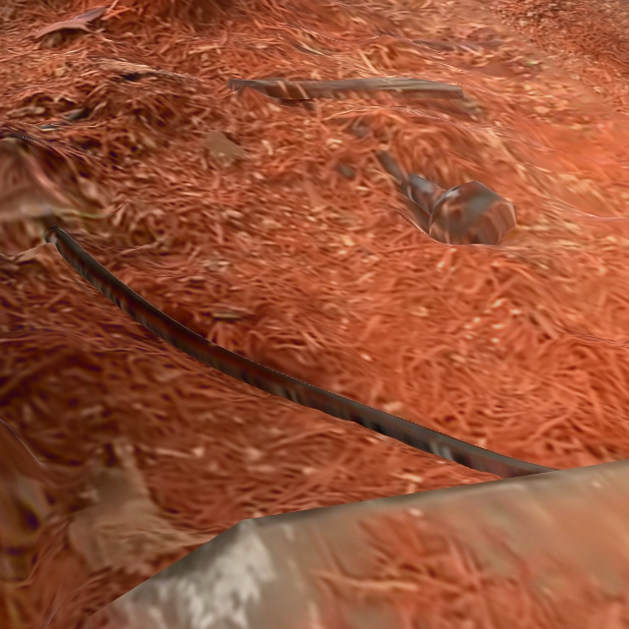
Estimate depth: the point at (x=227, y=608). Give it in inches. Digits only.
15.3
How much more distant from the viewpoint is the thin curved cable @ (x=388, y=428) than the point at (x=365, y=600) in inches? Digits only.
6.8
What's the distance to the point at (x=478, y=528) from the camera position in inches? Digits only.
17.2
